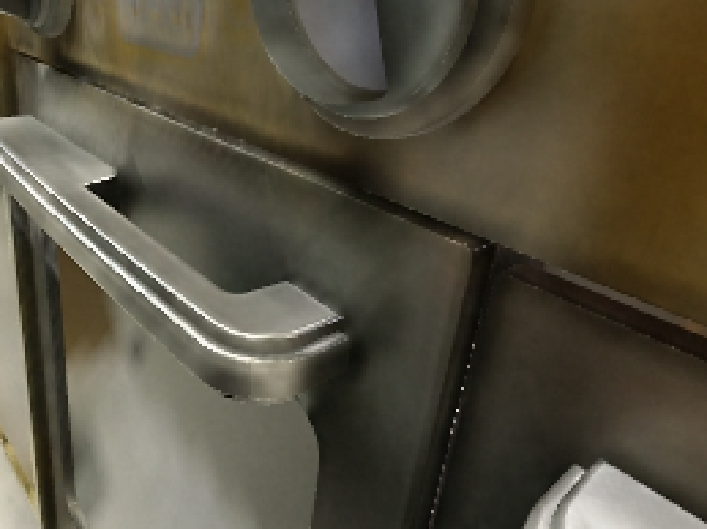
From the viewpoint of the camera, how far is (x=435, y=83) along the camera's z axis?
0.100 meters

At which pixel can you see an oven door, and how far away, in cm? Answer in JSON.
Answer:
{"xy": [233, 383], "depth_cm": 13.0}

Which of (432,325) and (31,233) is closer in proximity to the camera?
(432,325)

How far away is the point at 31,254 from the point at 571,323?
0.342 meters

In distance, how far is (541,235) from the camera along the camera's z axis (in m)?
0.109

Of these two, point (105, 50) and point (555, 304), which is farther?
point (105, 50)

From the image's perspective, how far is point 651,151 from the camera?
0.094 metres

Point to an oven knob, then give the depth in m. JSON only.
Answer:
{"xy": [342, 36], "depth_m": 0.094}

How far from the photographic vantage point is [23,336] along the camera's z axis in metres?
0.362

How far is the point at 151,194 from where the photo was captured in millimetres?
200

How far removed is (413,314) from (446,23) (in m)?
0.062

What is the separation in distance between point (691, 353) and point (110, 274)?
0.133m

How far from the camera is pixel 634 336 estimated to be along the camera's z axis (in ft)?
0.357

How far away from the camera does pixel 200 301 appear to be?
0.450 feet

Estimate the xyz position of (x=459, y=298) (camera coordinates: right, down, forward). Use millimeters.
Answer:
(19, 5, 119)

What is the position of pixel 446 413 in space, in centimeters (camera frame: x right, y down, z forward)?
(1.8, 3.1, 13.5)

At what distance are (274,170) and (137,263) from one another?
0.047m

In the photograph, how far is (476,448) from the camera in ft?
0.455
